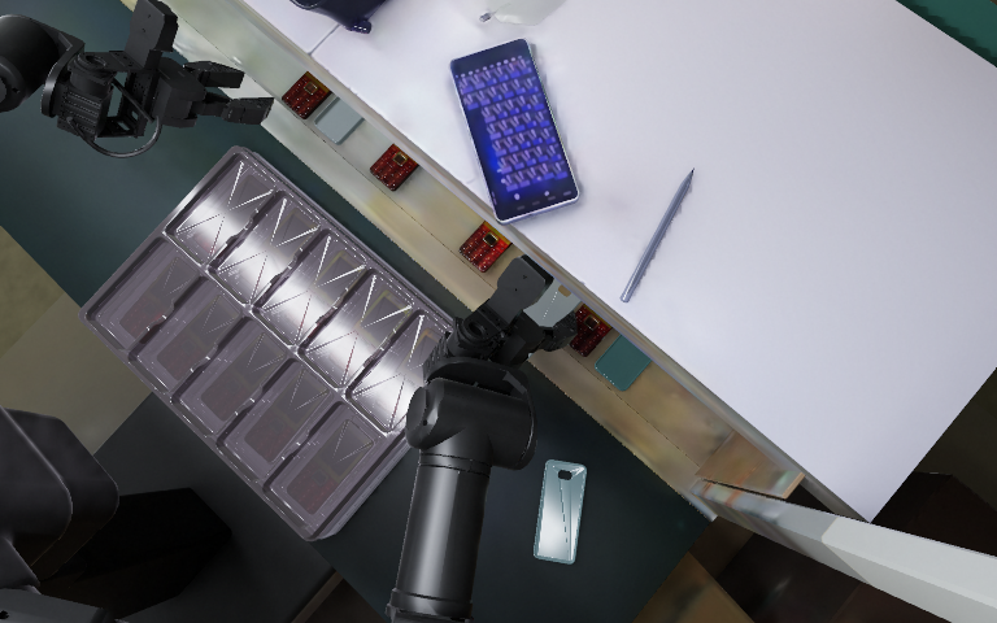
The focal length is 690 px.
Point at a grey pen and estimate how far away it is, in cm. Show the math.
Position in the image: (665, 223)
Endpoints: (623, 301), (694, 167)
Apparent size = √((694 − 623)² + (301 − 167)²) = 152 px
Real size ≈ 14.2 cm
Distance from the camera = focal length × real size ÷ apparent size = 690 × 14.2 ÷ 152 = 64.5 cm
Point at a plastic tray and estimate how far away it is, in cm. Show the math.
Position in the image: (294, 325)
Endpoints: (158, 226), (397, 448)
Apparent size = √((397 − 158)² + (448 − 226)²) = 326 px
Real size ≈ 49.2 cm
Distance from the camera = focal length × real size ÷ apparent size = 690 × 49.2 ÷ 326 = 104.1 cm
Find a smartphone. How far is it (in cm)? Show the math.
Position in the image: (513, 86)
Endpoints: (472, 144), (554, 117)
Apparent size = √((554 − 472)² + (144 − 117)²) = 86 px
Real size ≈ 8.0 cm
Distance from the camera = focal length × real size ÷ apparent size = 690 × 8.0 ÷ 86 = 64.2 cm
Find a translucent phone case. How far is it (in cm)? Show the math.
Position in the image: (557, 505)
Endpoints: (553, 561), (567, 462)
Apparent size = √((567 − 553)² + (561 − 462)²) = 100 px
Real size ≈ 13.9 cm
Distance from the camera = focal length × real size ÷ apparent size = 690 × 13.9 ÷ 100 = 95.9 cm
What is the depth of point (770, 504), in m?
0.64
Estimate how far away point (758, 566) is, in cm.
148.6
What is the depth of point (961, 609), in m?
0.34
